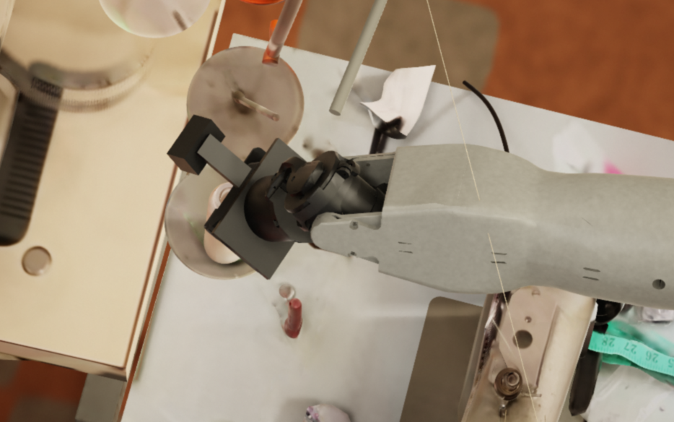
Can you tell me which is farther away, the dull red spool pin at pixel (291, 321) or the surface at (646, 295)?
The more distant is the dull red spool pin at pixel (291, 321).
At what distance from the camera does the surface at (237, 81) appear?
I'd say 2.75 metres.
Is the surface at (527, 260) farther from the camera than the green measuring tape at pixel (631, 355)? Write 1 for yes and 0 for no.
0
